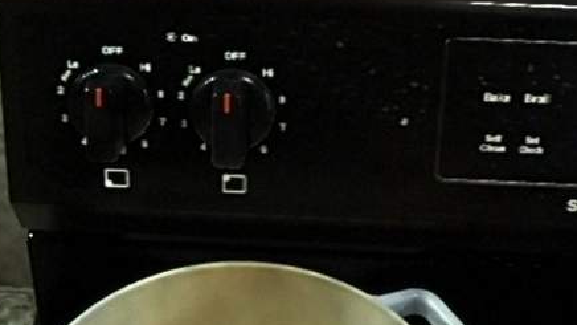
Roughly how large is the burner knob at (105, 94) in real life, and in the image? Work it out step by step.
Actual size ≈ 4.9 cm
Opposite edges: (94, 66), (126, 142)
Size in pixels = sqrt((126 - 94)^2 + (142 - 66)^2) = 82 px
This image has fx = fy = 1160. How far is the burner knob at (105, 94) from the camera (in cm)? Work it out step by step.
Distance from the camera = focal length * actual size / size in pixels = 1160 * 4.9 / 82 = 69.3 cm
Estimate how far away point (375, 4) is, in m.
0.663
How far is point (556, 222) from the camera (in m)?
0.706
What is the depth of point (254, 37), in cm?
67.4
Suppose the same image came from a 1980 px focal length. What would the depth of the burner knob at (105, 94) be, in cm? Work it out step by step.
Distance from the camera = focal length * actual size / size in pixels = 1980 * 4.9 / 82 = 118.3 cm
